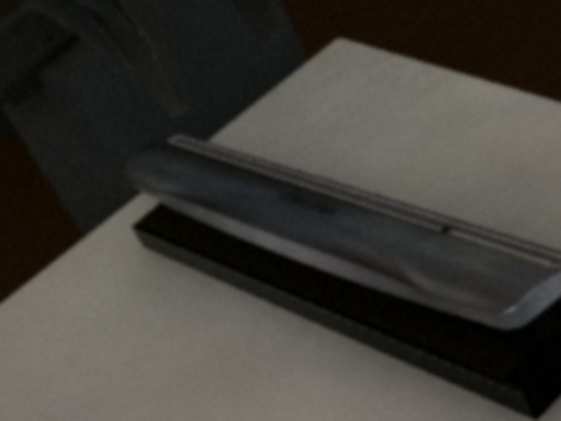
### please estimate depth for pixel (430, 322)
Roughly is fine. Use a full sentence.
The camera is separated from pixel (430, 322) by 49cm.

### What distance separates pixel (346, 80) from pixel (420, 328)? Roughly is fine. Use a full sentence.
Pixel (346, 80) and pixel (420, 328) are 23cm apart.

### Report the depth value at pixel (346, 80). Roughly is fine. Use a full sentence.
The depth of pixel (346, 80) is 69cm.

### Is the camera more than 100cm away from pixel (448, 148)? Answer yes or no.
no

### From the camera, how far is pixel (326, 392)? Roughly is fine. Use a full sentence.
The distance between the camera and pixel (326, 392) comes out to 51cm.

